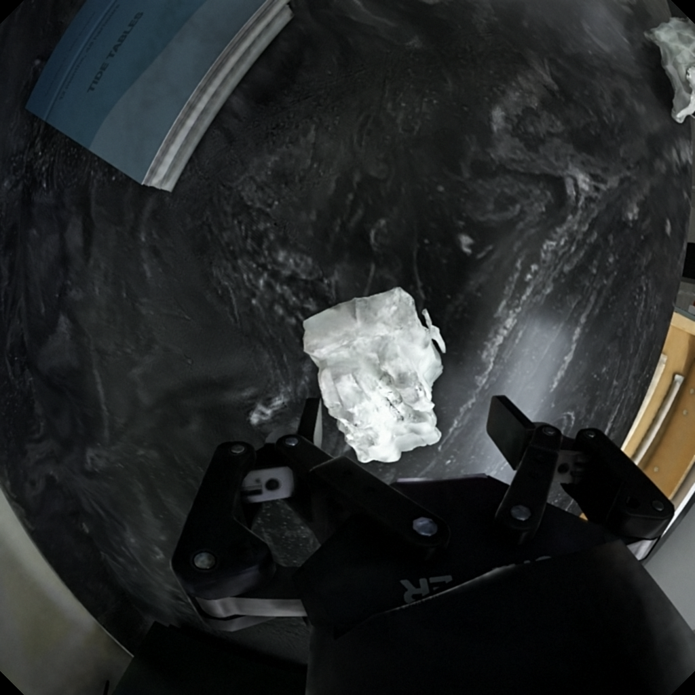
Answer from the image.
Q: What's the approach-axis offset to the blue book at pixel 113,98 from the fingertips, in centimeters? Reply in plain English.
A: Looks like 2.5 cm.
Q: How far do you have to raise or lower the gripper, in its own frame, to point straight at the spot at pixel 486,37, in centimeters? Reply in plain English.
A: The gripper's vertical error to the spot at pixel 486,37, expressed in its own frame, is 22.4 cm up.
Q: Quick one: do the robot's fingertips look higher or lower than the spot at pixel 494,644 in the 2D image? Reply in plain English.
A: In the 2D image, the robot's fingertips appear higher than the spot at pixel 494,644.
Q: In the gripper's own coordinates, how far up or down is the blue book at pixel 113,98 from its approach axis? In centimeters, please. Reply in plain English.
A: The TCP, moving up or down in the gripper frame to center on the blue book at pixel 113,98, needs to go 20.2 cm up.
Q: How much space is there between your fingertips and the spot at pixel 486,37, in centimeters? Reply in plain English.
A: It measures 23.2 cm.
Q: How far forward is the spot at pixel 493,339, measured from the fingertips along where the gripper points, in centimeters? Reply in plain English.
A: 2.4 cm.
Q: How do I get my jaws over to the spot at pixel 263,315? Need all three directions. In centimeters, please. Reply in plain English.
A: You'd move 8.2 cm left, 3.9 cm up and 4.3 cm forward.
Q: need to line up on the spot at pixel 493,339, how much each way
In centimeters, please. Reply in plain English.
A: Shift 5.8 cm right and 2.9 cm up.
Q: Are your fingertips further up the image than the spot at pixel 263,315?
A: No.
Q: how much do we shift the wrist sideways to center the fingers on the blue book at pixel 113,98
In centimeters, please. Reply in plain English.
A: For the blue book at pixel 113,98: 19.1 cm left.
